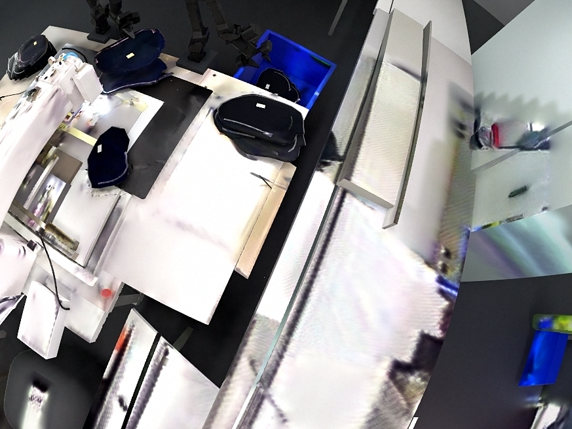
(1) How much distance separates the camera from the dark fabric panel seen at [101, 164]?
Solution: 869 millimeters
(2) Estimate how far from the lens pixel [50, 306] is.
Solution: 695 millimeters
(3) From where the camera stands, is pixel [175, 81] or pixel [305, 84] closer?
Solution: pixel [175, 81]
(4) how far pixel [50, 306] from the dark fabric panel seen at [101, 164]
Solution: 548 millimeters
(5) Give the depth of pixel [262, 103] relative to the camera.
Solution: 1002 millimeters
